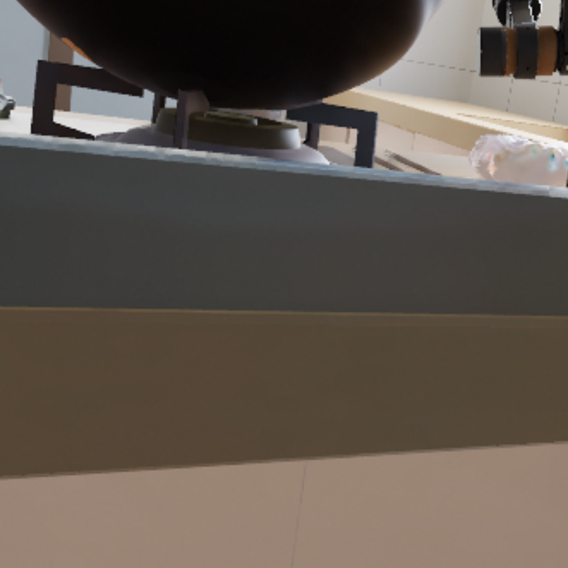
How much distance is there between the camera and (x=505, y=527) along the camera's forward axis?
3.569ft

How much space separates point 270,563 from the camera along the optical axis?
3.303ft

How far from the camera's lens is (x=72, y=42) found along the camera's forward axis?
49.5cm

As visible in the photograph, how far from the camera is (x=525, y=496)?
1081 millimetres

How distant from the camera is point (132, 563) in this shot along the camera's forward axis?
960 millimetres

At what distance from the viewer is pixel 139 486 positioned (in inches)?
36.75

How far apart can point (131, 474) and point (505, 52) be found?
2.227ft

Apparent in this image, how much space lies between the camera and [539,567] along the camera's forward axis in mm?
1126

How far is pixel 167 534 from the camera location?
3.149 ft

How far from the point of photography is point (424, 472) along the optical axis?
1026mm

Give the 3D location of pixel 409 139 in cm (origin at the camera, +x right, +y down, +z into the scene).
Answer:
(33.6, -38.6, 211.6)

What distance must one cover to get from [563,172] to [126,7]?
0.441 meters

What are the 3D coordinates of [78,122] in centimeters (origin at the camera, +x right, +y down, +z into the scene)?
(-17.2, -13.9, 72.8)

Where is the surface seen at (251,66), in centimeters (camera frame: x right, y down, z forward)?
(-1.7, -12.3, 45.9)

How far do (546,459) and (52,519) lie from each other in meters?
0.615
